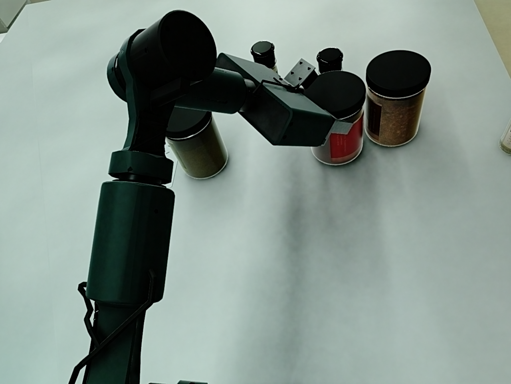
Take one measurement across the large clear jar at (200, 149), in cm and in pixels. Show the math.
Actual size ≈ 8.0 cm
Edges: (178, 161), (222, 139)
Apparent size = √((222 - 178)² + (161 - 139)²) = 49 px
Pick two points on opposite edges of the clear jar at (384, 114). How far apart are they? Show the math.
Actual size ≈ 8.0 cm
Edges: (364, 113), (420, 116)
Apparent size = √((420 - 364)² + (116 - 113)²) = 56 px
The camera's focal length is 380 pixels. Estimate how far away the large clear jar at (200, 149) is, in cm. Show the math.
Distance = focal length × actual size / apparent size = 380 × 8.0 / 49 = 62.0 cm
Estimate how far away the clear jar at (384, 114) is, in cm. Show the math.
Distance = focal length × actual size / apparent size = 380 × 8.0 / 56 = 54.3 cm
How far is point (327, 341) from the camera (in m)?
0.467
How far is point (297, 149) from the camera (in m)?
0.646
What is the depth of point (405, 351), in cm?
44.3
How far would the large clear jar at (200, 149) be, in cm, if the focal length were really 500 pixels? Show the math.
Distance = focal length × actual size / apparent size = 500 × 8.0 / 49 = 81.6 cm
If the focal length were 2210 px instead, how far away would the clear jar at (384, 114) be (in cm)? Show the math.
Distance = focal length × actual size / apparent size = 2210 × 8.0 / 56 = 315.7 cm
